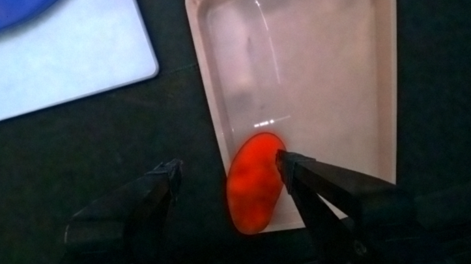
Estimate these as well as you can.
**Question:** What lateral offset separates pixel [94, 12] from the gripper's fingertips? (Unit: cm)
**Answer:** 9.3 centimetres to the left

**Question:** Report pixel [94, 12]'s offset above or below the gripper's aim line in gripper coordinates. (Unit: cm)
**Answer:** 8.4 centimetres up

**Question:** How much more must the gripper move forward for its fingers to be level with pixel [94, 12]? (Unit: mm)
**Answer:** About 68 millimetres

